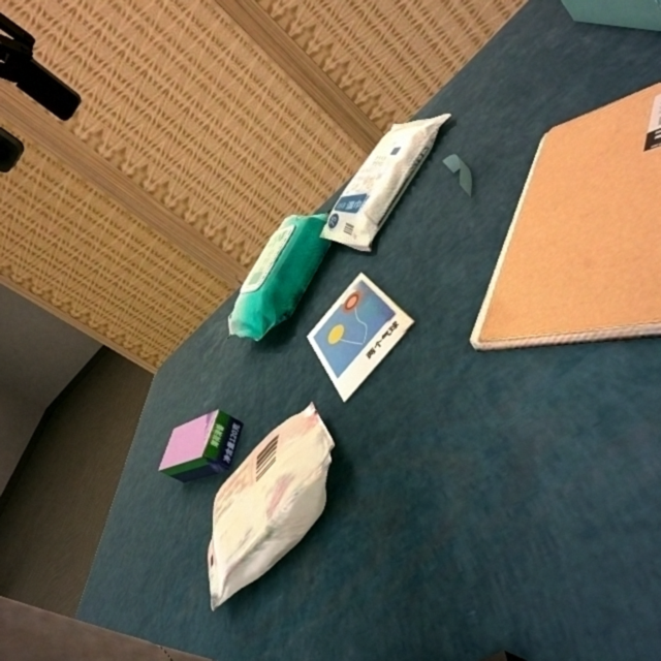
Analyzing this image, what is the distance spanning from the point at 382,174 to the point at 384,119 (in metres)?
0.80

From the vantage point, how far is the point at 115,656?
6.35 inches

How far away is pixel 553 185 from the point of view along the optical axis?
40.7 cm

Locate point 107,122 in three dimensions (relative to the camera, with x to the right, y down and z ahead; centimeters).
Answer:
(-46.5, -43.5, 110.4)

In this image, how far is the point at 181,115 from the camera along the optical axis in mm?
1166

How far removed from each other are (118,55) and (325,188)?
1.769ft

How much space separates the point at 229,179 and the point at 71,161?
1.091ft

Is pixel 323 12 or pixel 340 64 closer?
pixel 323 12

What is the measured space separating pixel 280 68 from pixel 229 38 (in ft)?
0.42

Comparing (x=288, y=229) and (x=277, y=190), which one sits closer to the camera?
(x=288, y=229)

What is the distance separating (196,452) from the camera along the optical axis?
1.846 feet

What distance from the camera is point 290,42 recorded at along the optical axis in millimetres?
1223

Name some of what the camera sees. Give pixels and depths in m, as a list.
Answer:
- green wet wipes pack (300,255): 0.648 m
- thin curved strip (464,177): 0.508 m
- white tissue pack (241,547): 0.409 m

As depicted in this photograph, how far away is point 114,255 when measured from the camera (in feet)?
4.17

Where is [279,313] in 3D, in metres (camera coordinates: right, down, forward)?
(-0.061, -0.020, 0.630)

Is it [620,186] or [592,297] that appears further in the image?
[620,186]

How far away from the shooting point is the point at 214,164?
3.988ft

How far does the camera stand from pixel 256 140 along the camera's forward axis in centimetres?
124.9
